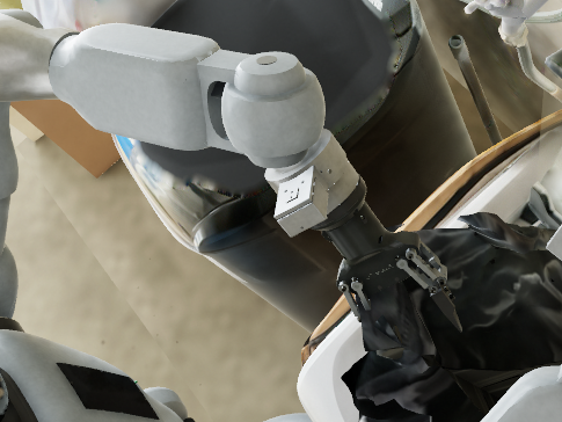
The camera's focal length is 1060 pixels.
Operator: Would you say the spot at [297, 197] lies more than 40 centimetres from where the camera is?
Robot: Yes
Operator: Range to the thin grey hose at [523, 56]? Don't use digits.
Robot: One hundred twenty-eight centimetres
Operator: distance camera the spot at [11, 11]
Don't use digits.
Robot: One hundred fifteen centimetres
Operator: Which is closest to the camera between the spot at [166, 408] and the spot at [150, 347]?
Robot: The spot at [166, 408]
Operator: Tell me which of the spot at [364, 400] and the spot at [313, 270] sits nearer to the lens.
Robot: The spot at [364, 400]
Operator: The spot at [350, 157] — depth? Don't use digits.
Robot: One hundred seventy centimetres
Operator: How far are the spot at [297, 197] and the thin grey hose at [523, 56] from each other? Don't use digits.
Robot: Forty-eight centimetres
